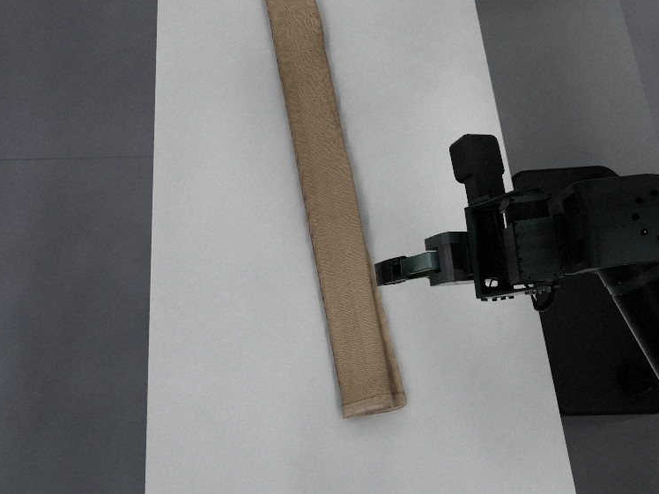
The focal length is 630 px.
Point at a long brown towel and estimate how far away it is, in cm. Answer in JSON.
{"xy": [296, 25], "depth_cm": 113.8}
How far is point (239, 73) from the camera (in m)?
1.12
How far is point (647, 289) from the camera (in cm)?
57.4
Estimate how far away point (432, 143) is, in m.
1.08
